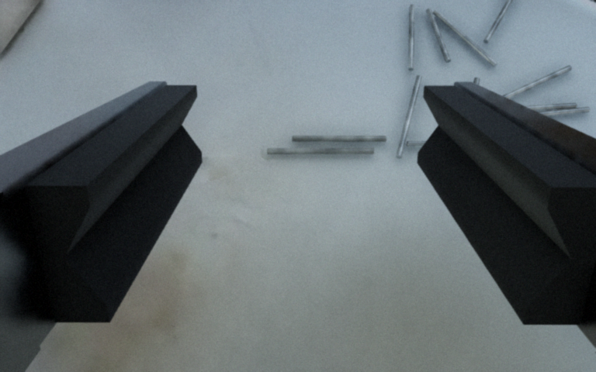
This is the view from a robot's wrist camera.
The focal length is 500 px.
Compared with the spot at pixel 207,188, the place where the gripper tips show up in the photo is higher.
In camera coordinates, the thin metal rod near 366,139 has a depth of 9.2 in.
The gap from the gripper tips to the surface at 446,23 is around 6.6 in.
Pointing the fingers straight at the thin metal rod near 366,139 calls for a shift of 1.1 in right and 1.3 in down.
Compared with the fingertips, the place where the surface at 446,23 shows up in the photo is higher.
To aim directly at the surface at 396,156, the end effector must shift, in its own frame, down.
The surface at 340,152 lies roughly 4.0 in from the fingertips.
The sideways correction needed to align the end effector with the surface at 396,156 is 1.7 in right.
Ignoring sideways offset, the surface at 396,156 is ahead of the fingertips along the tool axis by 3.6 in.
